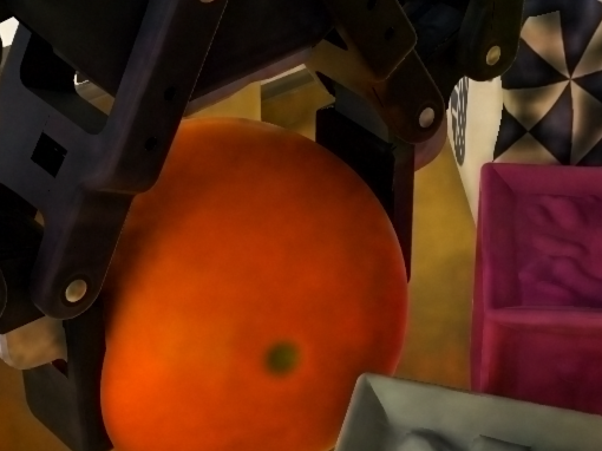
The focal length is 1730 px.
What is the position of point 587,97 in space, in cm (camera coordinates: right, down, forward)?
(6.5, -2.9, 39.4)

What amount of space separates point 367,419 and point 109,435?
5.4 centimetres

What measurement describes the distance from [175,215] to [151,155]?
27mm

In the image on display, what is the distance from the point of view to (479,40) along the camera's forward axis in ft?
1.105

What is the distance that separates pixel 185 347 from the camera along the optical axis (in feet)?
0.999

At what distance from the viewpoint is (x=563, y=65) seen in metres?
0.389

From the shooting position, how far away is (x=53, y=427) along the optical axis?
0.327m

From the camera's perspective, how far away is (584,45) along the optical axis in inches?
15.20

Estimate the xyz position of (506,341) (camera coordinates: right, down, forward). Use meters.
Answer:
(0.040, 0.023, 0.336)

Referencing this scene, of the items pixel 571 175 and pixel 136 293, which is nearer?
pixel 136 293

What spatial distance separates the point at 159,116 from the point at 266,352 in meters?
0.050

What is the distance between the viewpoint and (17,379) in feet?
1.298

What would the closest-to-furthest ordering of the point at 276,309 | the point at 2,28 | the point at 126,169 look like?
1. the point at 126,169
2. the point at 276,309
3. the point at 2,28

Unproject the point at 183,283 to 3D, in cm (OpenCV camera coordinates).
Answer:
(-2.1, 1.0, 30.4)

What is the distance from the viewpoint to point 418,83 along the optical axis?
330mm

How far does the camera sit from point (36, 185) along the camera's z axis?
0.293 meters

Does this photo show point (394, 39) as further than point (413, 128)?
No

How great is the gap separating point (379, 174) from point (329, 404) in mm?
52

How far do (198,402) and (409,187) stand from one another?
6.8 centimetres

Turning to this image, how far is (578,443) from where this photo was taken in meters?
0.290

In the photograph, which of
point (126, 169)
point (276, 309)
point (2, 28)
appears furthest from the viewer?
point (2, 28)

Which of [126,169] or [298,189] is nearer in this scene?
[126,169]

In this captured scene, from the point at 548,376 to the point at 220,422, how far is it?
72 mm
